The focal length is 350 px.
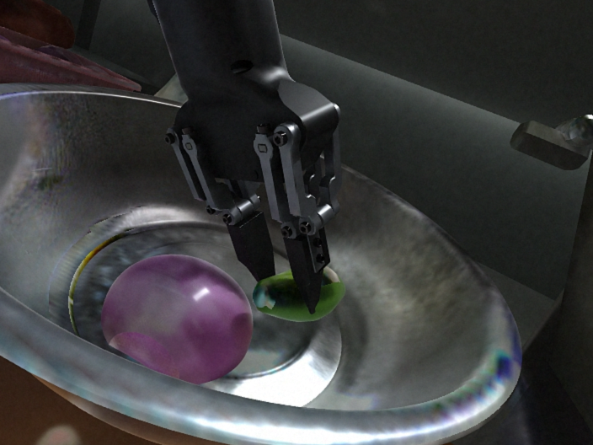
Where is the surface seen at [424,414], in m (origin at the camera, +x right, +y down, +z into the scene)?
(0.038, 0.057, 0.104)

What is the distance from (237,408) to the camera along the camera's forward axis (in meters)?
0.08

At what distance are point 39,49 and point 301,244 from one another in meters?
0.61

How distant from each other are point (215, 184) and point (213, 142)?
24 millimetres

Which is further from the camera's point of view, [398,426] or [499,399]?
[499,399]

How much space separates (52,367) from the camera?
75 mm

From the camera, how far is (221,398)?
84 millimetres

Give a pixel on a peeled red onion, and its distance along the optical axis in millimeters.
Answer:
(205, 308), 195 millimeters

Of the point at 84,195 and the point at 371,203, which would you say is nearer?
the point at 84,195

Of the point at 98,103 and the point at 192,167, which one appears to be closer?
the point at 192,167

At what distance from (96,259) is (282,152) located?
0.582ft

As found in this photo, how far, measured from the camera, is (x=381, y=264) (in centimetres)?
31.3

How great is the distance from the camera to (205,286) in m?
0.20

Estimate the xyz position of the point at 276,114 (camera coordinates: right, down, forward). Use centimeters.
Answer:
(-0.8, -4.4, 14.1)

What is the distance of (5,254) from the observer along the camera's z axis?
17.8 cm

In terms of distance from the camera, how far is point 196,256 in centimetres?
28.9

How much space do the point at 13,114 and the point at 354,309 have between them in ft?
0.87

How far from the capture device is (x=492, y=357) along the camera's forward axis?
15.0cm
